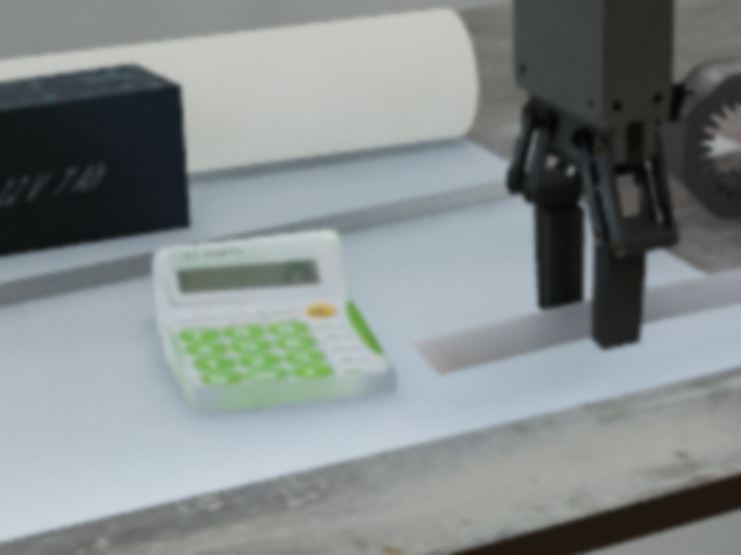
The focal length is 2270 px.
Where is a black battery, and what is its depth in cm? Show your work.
Position in the image: (54, 142)
Opposite edges: (6, 81), (30, 252)
Size in pixels = √((30 − 6)² + (252 − 81)²) = 173 px
True size ≈ 10.9 cm
Distance = focal length × true size / size in pixels = 2270 × 10.9 / 173 = 143.0 cm
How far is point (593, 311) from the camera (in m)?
1.170
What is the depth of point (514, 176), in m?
1.207
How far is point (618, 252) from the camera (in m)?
1.121
